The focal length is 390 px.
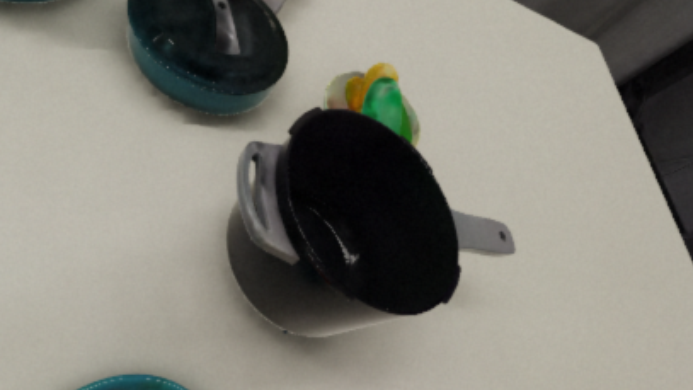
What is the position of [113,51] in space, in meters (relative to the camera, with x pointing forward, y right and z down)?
(0.254, -0.160, -0.097)

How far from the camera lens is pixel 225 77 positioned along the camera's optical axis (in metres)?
0.254

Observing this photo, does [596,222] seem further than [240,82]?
Yes

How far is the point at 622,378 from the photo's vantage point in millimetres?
394

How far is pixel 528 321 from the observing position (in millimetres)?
361

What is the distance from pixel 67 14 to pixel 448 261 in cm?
29.0

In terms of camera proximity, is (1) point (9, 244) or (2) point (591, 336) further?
(2) point (591, 336)

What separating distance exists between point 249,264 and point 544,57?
0.570 meters

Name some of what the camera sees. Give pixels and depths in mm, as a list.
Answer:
- black pot (332, 264): 271 mm
- small toy frying pan (203, 99): 255 mm
- toy cookware (213, 43): 255 mm

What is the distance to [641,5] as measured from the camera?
1.282 meters

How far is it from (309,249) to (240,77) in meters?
0.153

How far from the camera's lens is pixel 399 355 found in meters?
0.274

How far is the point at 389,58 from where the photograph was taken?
42.0 cm

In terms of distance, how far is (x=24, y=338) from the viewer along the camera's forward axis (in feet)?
0.531

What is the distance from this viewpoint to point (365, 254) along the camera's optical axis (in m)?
0.282

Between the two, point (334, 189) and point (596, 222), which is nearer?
point (334, 189)

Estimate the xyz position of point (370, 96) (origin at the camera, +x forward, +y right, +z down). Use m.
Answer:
(0.287, 0.013, -0.067)

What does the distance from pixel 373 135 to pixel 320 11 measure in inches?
8.37
